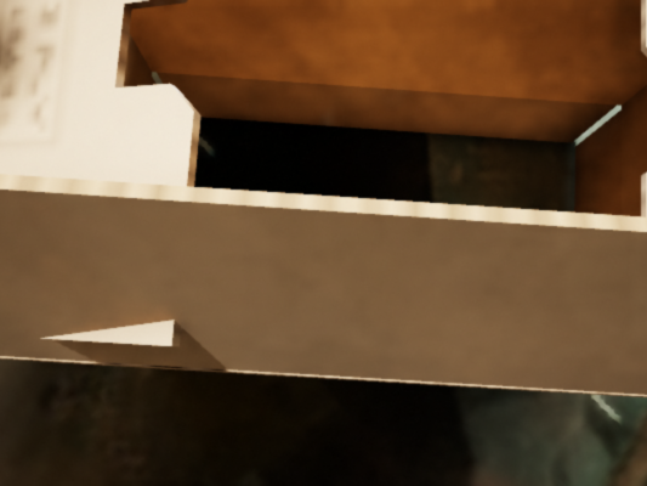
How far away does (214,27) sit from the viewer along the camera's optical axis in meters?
0.330

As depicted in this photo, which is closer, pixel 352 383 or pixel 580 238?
pixel 580 238

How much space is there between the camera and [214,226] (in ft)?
0.415

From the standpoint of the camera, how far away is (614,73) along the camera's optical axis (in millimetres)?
348

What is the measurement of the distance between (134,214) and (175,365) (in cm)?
6.5

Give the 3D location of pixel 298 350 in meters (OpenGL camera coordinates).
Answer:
(-0.006, -0.024, -0.169)

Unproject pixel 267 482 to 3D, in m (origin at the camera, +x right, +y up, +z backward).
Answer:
(-0.032, -0.139, -0.428)

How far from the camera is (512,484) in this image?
429mm

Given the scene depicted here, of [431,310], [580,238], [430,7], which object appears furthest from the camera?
[430,7]

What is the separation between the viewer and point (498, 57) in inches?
13.39

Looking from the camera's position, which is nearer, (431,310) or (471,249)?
(471,249)

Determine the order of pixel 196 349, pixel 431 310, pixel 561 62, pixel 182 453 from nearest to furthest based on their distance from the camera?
1. pixel 431 310
2. pixel 196 349
3. pixel 561 62
4. pixel 182 453

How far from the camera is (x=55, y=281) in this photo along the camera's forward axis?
0.147 metres

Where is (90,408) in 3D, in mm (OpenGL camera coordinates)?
(-135, -96, -434)

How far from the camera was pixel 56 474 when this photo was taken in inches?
16.85

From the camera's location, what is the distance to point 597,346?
15.9 centimetres

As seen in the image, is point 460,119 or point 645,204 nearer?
point 645,204

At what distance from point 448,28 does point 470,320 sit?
197 mm

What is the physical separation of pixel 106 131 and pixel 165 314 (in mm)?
47

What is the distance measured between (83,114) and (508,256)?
106 mm

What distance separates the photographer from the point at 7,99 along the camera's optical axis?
0.186 meters

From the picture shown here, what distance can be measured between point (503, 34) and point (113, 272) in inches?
9.07
